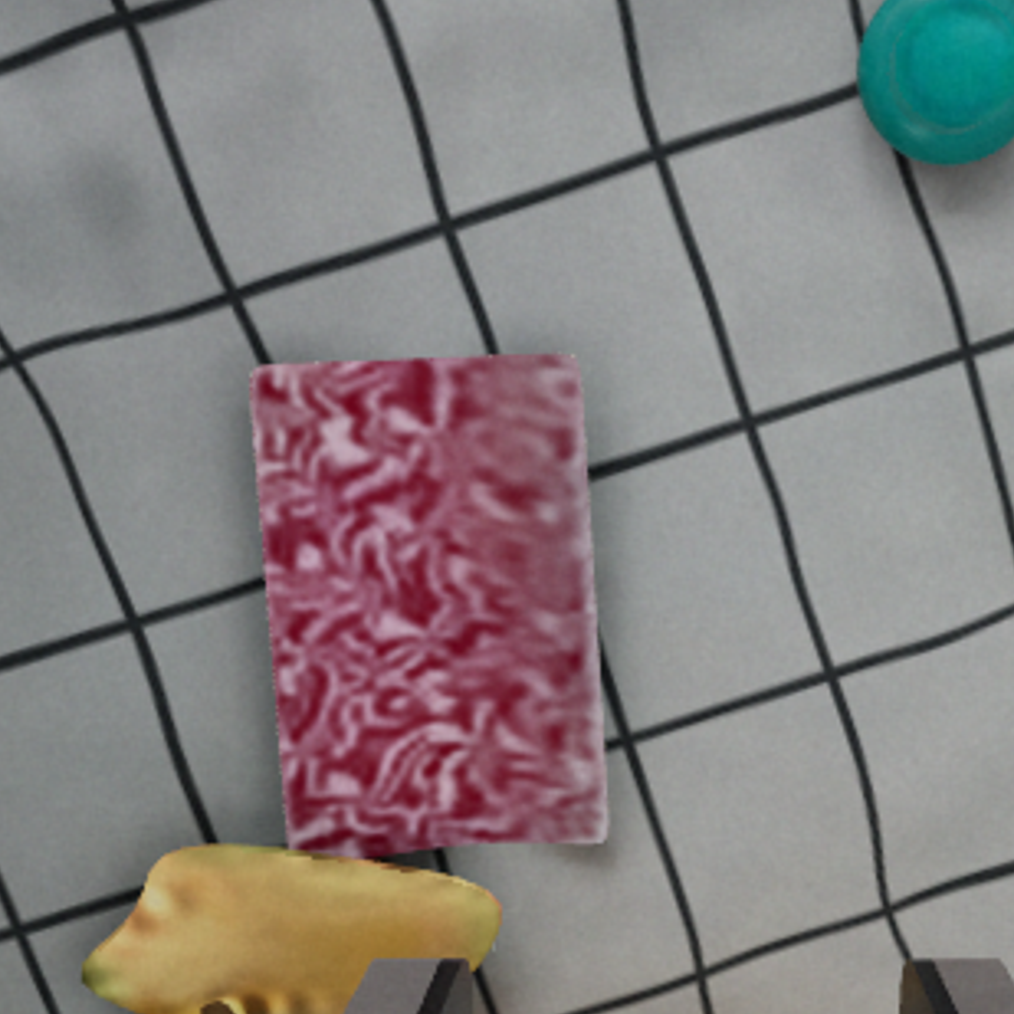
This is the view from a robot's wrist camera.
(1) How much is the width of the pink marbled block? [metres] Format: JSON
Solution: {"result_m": 0.054}
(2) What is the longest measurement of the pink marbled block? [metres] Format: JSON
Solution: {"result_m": 0.086}
